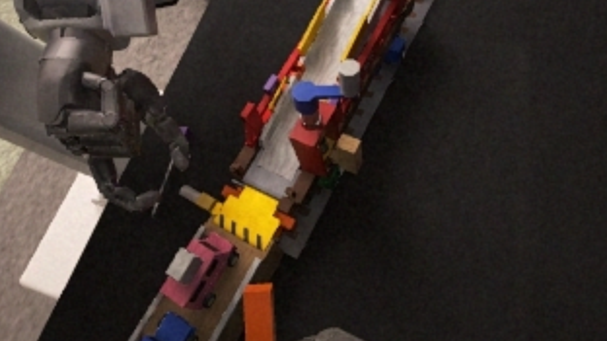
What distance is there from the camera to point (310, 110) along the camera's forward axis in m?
0.283

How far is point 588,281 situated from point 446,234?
12.2 centimetres

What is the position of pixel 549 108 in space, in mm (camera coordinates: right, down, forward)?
(276, -73, 430)

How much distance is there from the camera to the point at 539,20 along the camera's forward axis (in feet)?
1.575

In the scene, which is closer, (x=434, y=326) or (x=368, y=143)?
(x=434, y=326)

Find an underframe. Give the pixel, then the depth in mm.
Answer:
[300, 195], 369 mm

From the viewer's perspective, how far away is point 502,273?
0.371 m

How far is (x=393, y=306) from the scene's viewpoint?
374 mm

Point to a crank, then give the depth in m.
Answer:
[306,106], 0.278 m

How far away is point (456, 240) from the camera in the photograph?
0.390 metres

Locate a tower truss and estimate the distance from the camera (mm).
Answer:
(308,139), 311 mm

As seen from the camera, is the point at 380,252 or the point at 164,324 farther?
the point at 380,252

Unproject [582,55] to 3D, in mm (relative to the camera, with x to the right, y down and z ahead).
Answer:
(329, -139, 450)

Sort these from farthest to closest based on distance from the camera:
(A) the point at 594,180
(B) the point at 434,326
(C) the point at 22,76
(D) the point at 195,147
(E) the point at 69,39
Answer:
(C) the point at 22,76 > (D) the point at 195,147 > (A) the point at 594,180 > (B) the point at 434,326 > (E) the point at 69,39

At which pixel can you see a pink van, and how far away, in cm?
(220,254), 33.3 cm

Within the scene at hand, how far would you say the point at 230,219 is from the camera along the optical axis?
38.0 centimetres

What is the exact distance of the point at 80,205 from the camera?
39.13 inches

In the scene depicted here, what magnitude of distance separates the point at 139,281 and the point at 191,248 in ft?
0.482

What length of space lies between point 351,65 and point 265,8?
392 mm

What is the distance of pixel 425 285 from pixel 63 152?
1.886ft

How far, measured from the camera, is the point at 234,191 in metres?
0.396
